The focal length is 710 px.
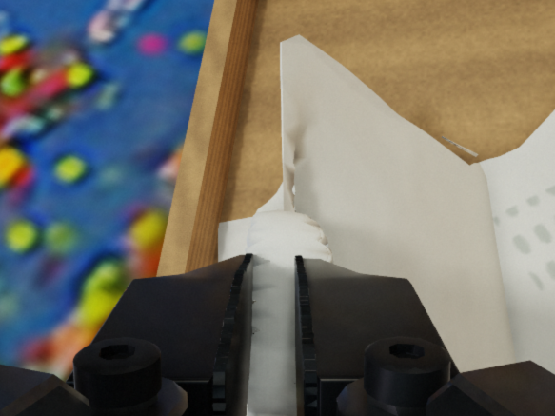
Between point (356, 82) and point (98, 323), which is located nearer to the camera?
point (356, 82)

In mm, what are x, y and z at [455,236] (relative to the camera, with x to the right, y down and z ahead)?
(41, 7, 163)

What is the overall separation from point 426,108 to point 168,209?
87 mm

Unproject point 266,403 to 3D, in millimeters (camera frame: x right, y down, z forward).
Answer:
(-2, 29, 106)

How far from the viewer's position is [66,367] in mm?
213

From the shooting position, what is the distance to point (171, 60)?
25.9 centimetres

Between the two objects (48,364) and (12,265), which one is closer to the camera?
(48,364)

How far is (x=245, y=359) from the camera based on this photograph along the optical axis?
0.089m

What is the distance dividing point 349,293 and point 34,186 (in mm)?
195

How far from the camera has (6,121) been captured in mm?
268

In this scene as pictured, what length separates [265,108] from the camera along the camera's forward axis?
0.227 metres

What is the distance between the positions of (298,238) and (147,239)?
0.122m

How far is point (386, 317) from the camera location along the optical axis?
0.072m

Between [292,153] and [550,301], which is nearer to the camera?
[292,153]

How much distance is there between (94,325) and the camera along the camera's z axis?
0.217 m

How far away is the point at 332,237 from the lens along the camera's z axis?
5.31 inches

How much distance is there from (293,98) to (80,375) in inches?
3.70
